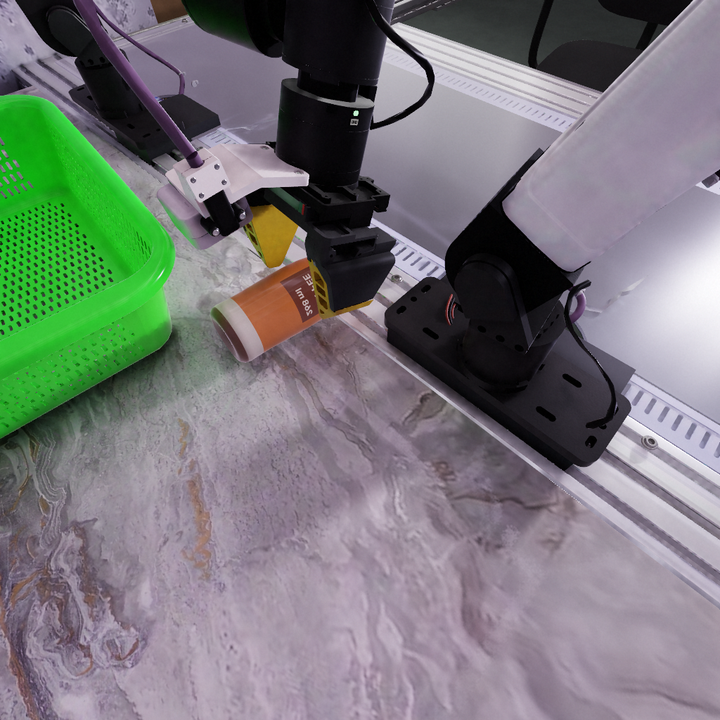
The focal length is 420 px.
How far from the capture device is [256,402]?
353 millimetres

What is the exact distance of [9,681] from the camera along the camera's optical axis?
0.250 meters

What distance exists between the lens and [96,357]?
0.332 metres

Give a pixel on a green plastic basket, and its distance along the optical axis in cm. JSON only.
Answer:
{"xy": [84, 189], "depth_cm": 43.5}

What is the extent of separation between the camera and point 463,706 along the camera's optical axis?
0.242 m

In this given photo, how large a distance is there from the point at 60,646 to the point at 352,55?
385mm

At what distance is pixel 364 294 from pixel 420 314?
88 mm

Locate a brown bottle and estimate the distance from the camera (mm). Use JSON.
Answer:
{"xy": [262, 324], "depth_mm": 339}

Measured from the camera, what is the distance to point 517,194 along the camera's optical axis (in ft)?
0.684

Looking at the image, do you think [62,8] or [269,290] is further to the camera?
[62,8]

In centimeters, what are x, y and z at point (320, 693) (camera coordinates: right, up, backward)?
(-2.3, -19.6, -24.6)

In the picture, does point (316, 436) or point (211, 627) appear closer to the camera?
point (211, 627)

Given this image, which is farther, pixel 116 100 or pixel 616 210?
pixel 116 100

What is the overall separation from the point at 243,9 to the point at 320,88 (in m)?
0.057

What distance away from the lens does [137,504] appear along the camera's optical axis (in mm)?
307

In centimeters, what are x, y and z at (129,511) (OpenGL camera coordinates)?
(-16.7, -11.0, -30.4)

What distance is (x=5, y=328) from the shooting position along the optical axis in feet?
1.290

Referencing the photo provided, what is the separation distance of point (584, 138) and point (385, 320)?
21.2 centimetres

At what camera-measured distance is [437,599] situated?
10.71 inches
